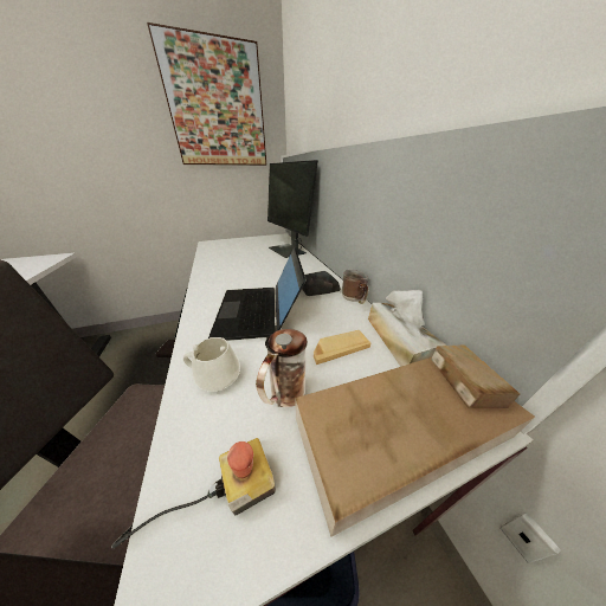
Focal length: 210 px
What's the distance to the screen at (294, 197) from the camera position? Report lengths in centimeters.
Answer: That's 127 cm.
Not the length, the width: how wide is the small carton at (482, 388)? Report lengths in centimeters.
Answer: I'd put it at 9 cm.
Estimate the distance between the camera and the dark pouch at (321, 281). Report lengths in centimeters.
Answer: Approximately 95 cm.
